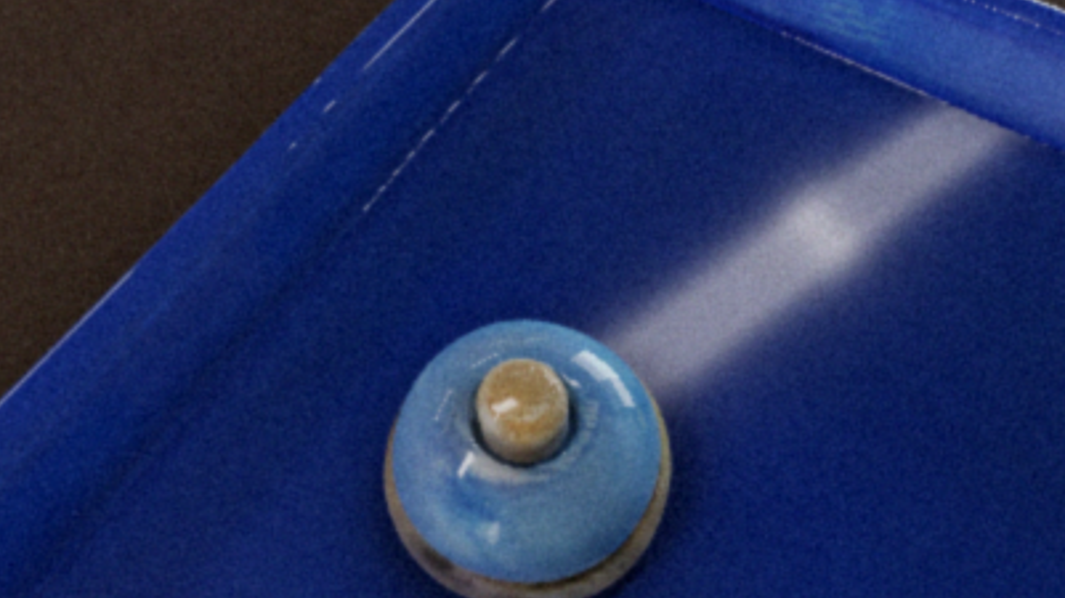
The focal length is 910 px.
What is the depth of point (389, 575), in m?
0.209
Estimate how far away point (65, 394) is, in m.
0.207
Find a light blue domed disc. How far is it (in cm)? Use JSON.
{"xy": [482, 458], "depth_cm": 18.5}
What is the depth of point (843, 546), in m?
0.211
